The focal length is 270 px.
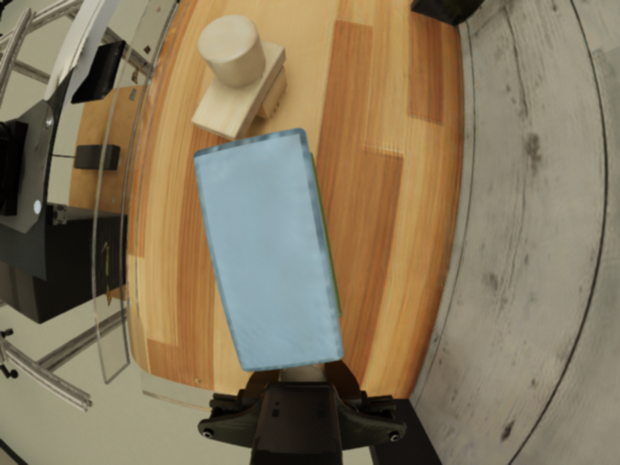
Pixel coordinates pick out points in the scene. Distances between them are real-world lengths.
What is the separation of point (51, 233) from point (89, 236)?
0.098m

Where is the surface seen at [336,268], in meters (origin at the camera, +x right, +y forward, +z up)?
(0.018, 0.182, -0.024)

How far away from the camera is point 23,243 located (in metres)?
0.151

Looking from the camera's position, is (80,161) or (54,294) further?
(80,161)

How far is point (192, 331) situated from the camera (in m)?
0.185

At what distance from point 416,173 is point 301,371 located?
0.150 m

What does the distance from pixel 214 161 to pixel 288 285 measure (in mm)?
34

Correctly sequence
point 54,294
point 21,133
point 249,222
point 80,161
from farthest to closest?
point 80,161 > point 54,294 > point 21,133 > point 249,222

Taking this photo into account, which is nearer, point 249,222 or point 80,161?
point 249,222

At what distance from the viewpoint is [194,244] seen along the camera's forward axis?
17.9 cm

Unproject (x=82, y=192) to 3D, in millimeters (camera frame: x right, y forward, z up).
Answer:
(-594, 531, 105)

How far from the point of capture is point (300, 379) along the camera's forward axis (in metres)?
0.150

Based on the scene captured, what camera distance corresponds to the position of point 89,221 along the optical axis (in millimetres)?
382

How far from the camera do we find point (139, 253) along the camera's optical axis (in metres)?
0.179

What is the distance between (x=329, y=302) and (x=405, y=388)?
18.8cm

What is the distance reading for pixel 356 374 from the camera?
7.49 inches

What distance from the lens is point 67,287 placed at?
329 mm
